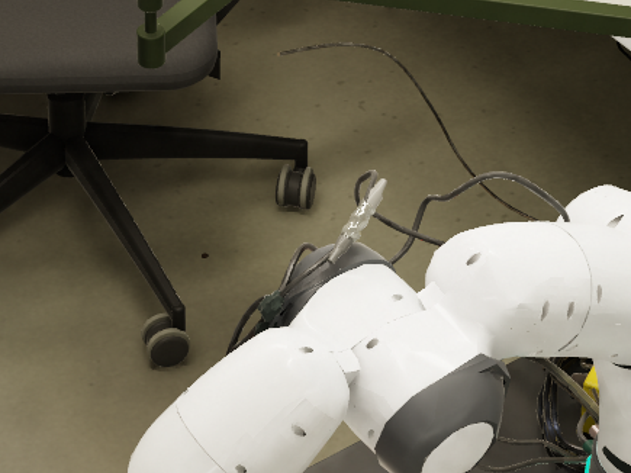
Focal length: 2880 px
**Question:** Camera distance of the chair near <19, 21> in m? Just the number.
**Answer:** 4.04

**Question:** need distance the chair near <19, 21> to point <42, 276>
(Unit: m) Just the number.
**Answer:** 0.46

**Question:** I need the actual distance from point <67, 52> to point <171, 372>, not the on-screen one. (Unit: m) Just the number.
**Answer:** 0.50

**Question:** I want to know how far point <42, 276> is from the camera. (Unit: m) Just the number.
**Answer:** 4.33

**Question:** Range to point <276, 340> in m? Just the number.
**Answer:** 2.20

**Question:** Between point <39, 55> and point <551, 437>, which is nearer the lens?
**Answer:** point <551, 437>

